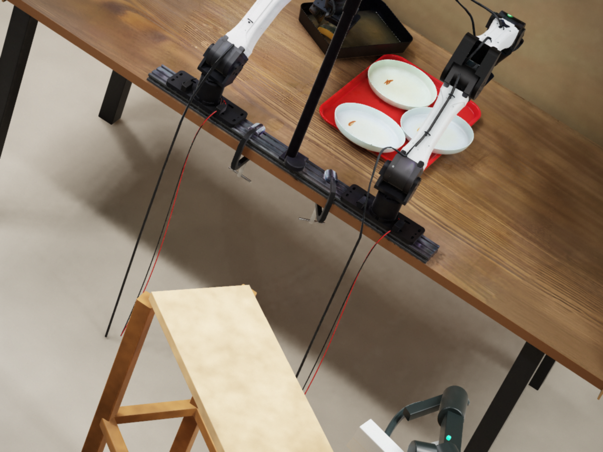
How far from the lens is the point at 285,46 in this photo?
4.543 meters

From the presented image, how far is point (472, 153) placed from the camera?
4460 mm

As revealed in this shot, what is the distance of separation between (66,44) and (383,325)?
1.348 metres

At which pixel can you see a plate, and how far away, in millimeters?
[368, 118], 4416 millimeters

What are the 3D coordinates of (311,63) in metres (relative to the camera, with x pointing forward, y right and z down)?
(4.526, 0.025, -0.407)

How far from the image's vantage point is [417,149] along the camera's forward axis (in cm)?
405.5

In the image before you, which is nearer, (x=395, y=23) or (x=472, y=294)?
(x=472, y=294)

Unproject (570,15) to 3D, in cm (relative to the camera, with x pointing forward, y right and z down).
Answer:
(454.2, 67.5, -52.8)

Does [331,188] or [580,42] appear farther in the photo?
[580,42]

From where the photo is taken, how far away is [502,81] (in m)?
4.724

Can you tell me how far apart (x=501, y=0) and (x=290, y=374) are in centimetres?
147.3

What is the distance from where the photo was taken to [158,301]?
3587 mm

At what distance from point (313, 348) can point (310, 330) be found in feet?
0.218

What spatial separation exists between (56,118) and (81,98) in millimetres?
135

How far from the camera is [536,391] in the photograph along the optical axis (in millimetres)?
5023

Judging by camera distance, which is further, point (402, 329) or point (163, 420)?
point (402, 329)

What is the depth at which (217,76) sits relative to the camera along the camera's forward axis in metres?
4.178

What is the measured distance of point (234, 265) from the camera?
5015 mm
